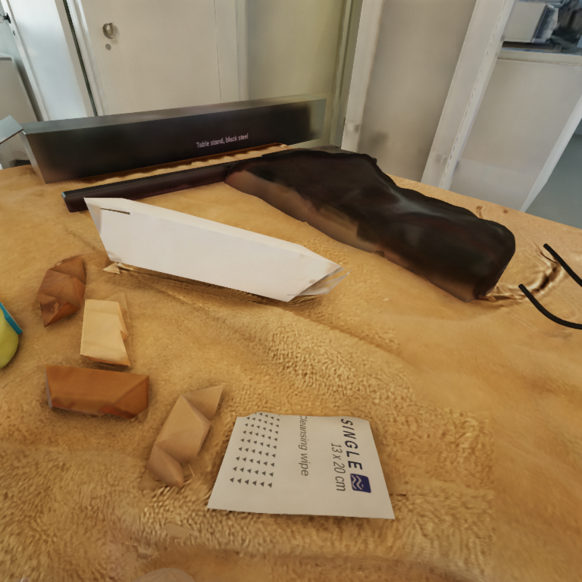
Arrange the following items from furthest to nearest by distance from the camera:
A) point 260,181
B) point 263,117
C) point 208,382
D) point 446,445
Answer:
point 263,117, point 260,181, point 208,382, point 446,445

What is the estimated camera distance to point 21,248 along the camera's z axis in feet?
1.062

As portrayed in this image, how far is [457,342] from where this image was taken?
25.2 centimetres

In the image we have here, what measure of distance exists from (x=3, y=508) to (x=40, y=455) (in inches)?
1.00

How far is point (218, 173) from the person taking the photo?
477 mm

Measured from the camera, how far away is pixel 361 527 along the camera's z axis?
6.08 inches

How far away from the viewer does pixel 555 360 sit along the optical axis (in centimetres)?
24.9

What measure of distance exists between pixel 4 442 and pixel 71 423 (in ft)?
0.107

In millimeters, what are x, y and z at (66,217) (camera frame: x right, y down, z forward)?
(-257, -84, 378)

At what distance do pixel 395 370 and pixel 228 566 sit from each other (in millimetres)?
132

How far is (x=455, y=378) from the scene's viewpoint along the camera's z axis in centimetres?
22.4

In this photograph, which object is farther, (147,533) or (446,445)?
(446,445)

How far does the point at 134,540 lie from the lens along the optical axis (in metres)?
0.143

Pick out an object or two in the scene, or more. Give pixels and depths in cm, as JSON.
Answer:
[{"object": "pale faceted block", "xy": [107, 340], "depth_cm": 21.5}, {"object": "light brown faceted block", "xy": [175, 436], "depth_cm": 16.8}, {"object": "long white package", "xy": [183, 238], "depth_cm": 24.4}, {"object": "black bag", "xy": [446, 257], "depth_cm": 29.7}, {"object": "long black box", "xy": [67, 138], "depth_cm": 43.8}, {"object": "white sachet packet", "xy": [303, 465], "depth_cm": 16.3}]

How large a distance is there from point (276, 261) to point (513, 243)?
20.8cm

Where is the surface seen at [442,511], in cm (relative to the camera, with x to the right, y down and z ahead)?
(7.5, 10.8, 16.3)

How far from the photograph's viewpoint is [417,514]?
0.532 ft

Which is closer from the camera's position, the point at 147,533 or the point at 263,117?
the point at 147,533
